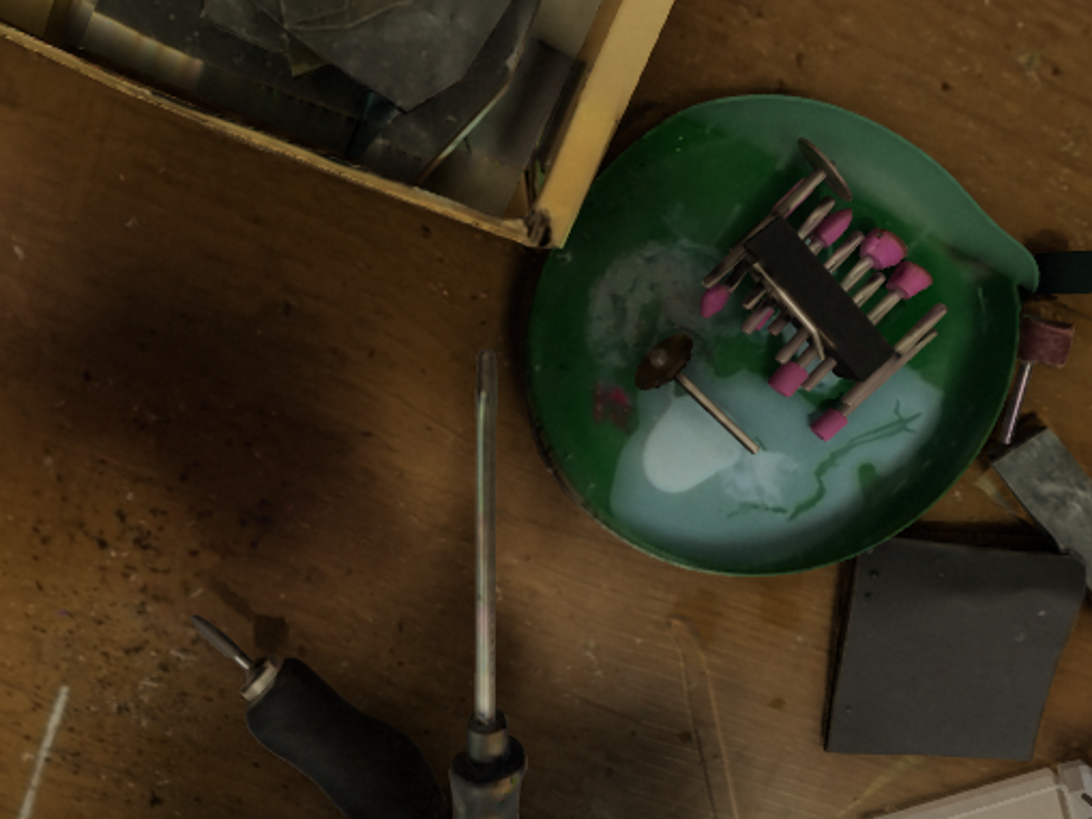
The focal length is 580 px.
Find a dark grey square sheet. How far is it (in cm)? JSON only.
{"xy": [979, 663], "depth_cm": 16.9}
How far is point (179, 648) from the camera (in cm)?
17.7
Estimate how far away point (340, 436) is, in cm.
16.7
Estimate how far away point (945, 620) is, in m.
0.167
